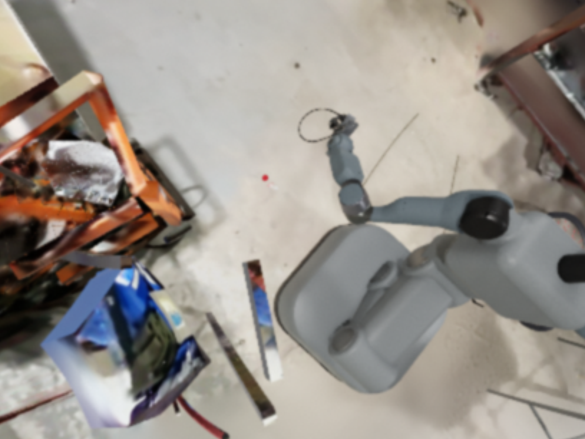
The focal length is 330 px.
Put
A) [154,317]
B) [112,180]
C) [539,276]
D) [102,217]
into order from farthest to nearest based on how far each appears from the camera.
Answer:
[539,276] > [112,180] > [154,317] > [102,217]

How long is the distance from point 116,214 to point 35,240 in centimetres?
45.3

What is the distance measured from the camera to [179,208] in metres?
1.296

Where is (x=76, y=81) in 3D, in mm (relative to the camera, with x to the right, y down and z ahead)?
(-496, -316, 666)

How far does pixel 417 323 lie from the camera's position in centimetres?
125.7

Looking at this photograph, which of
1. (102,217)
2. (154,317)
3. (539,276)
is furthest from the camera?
(539,276)

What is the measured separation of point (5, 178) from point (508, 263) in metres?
1.380

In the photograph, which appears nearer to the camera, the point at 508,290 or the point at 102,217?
the point at 102,217

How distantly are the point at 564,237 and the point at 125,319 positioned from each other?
43.68 inches

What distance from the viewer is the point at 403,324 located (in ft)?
4.075

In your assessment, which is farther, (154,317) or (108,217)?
(154,317)

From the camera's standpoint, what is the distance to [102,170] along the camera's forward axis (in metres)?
0.842

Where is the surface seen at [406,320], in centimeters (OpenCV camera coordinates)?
(35.3, 35.2, 124.5)

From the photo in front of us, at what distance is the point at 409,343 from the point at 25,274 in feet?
3.938

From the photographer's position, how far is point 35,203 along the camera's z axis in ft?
2.841

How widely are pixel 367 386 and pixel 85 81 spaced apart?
4.180ft

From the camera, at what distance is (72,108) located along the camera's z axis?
2.234 feet

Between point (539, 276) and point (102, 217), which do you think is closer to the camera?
point (102, 217)

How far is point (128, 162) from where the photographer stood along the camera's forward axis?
71.0 centimetres

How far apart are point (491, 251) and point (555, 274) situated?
143 mm

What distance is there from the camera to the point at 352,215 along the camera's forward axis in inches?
47.45

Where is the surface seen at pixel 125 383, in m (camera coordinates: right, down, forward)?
(-0.369, 0.362, 0.637)

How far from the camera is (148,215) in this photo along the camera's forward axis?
39.21 inches
